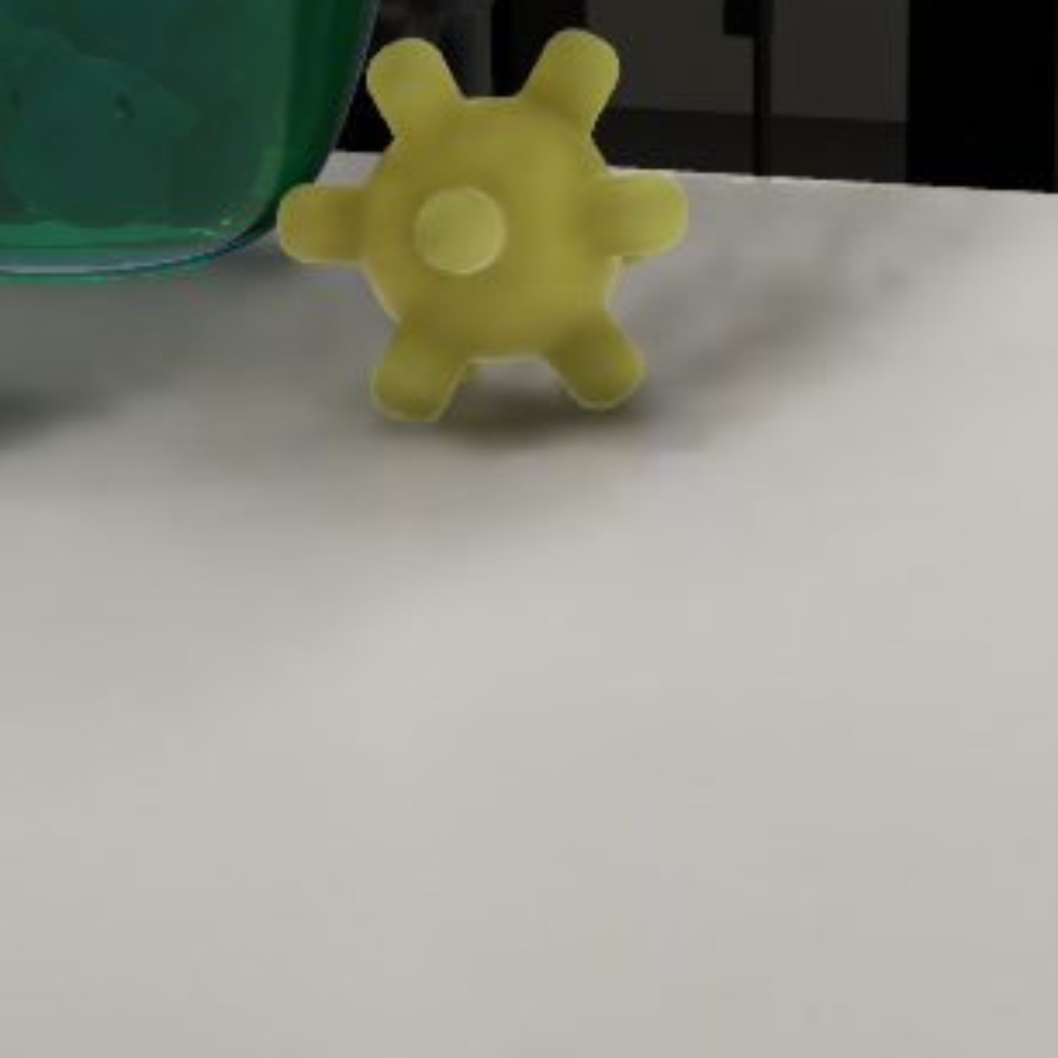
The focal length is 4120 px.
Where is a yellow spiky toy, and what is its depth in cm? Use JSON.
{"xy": [444, 226], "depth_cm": 72.3}
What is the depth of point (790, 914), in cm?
47.6
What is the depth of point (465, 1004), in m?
0.445
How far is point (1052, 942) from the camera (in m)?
0.467
